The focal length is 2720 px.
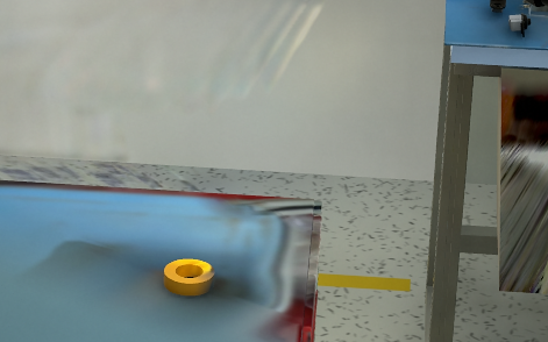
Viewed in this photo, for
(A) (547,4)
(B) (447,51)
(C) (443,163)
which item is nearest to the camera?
(A) (547,4)

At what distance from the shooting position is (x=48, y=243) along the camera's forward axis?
396.1 centimetres

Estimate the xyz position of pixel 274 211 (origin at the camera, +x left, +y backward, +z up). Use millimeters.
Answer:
(0, -4080, -60)

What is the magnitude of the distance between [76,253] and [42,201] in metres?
0.168

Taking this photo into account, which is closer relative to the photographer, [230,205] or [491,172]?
[230,205]

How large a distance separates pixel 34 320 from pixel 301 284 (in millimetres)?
394

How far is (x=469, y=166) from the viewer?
5.639m

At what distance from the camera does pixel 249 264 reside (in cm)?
392.8

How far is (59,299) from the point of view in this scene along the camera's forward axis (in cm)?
381.6

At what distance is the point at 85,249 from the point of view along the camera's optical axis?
3.950 meters

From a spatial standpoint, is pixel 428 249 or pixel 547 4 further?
pixel 428 249

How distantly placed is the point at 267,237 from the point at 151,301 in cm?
25.8

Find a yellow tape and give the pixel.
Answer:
(199, 268)

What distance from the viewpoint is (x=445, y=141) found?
179.50 inches

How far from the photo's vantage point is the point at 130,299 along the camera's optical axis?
3824 millimetres

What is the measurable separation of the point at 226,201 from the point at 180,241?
5.73 inches

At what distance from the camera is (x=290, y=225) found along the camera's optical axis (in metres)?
4.042

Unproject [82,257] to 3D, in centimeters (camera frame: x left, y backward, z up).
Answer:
(27.8, -392.7, -12.5)
